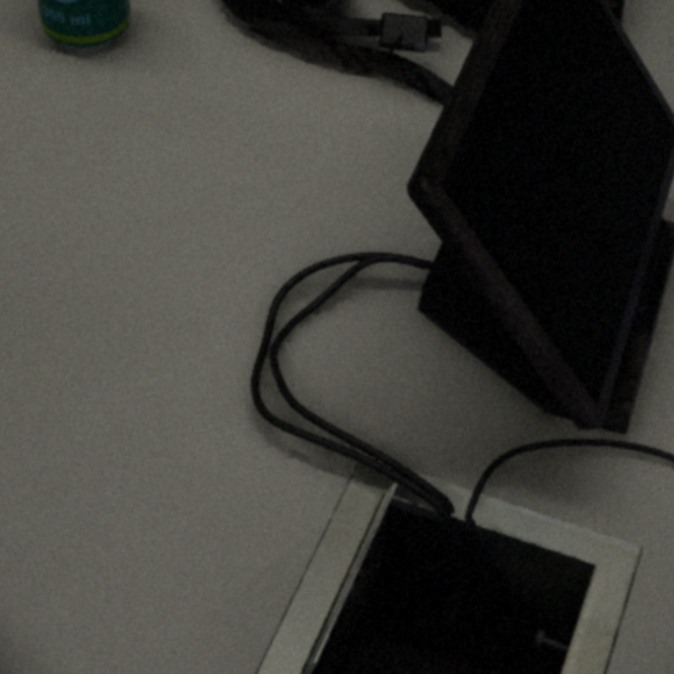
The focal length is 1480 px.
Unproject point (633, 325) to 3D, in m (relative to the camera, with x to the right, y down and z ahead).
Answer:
(0.174, -0.007, 0.867)

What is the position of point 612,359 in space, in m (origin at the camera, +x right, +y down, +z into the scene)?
(0.148, 0.012, 0.797)

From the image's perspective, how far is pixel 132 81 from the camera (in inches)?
41.06

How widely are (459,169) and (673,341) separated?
237 millimetres

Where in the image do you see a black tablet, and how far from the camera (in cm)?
(568,148), 80.8 cm

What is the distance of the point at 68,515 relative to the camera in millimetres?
793

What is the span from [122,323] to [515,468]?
24.9 centimetres

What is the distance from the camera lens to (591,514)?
0.80 metres

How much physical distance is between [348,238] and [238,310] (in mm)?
93

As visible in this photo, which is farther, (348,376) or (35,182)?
(35,182)

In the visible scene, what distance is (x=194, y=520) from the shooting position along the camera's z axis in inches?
31.21

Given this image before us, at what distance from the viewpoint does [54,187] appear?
0.97m

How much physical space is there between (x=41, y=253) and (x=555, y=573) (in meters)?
0.37

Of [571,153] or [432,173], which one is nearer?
[432,173]

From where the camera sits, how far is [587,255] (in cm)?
80.0

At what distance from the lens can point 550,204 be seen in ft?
2.56

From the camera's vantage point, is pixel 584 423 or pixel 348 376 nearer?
pixel 584 423

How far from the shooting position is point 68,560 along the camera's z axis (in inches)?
30.49
